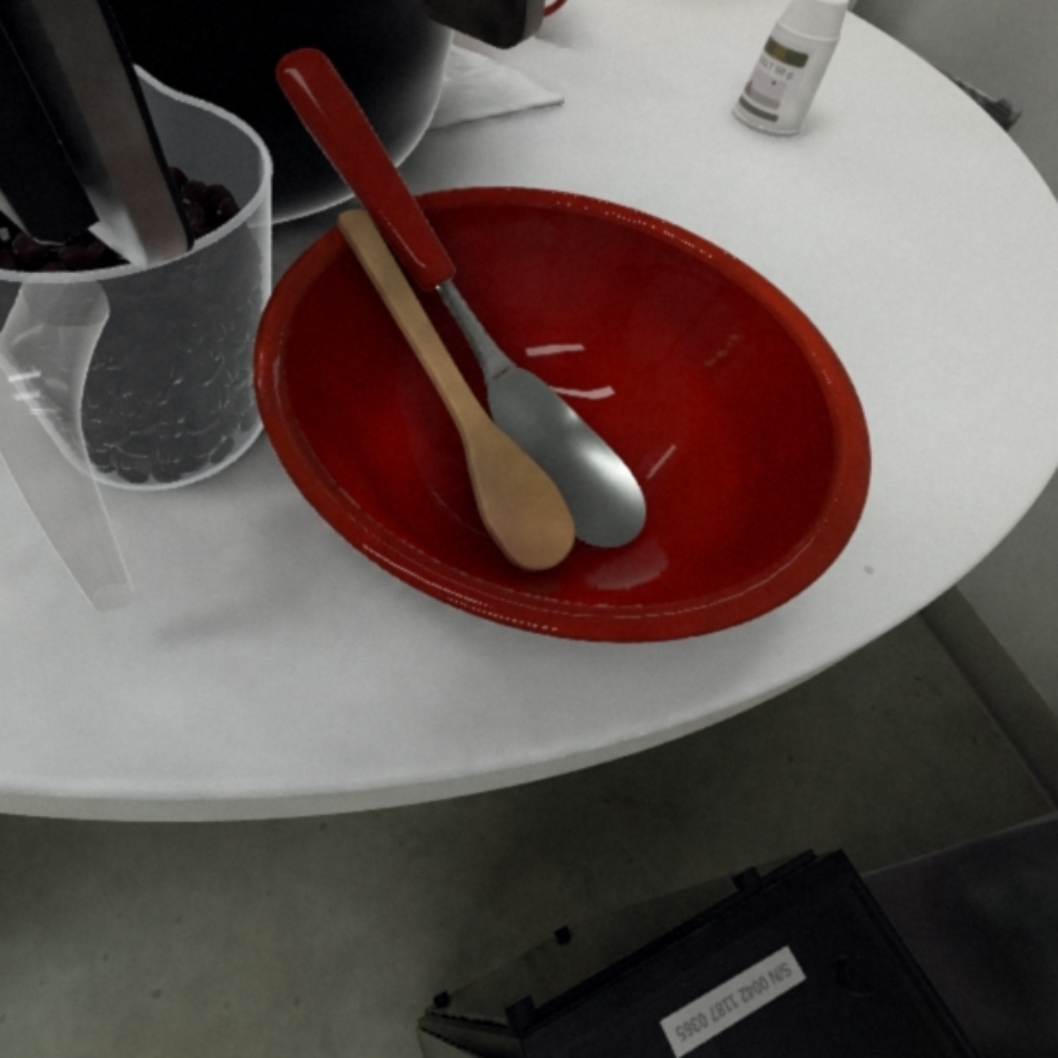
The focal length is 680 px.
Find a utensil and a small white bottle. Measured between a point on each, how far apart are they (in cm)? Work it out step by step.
Utensil: at (592, 491), depth: about 20.6 cm
Small white bottle: at (794, 61), depth: about 38.0 cm
Difference in the image plane: about 27.2 cm
Depth difference = 38.0 - 20.6 = 17.4 cm
Total distance = sqrt(difference in the image plane^2 + depth difference^2) = sqrt(27.2^2 + 17.4^2) = 32.3 cm
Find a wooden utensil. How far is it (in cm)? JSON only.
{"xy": [508, 508], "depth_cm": 18.9}
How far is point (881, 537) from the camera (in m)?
0.225
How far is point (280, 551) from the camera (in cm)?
19.7
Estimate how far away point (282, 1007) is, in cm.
66.0
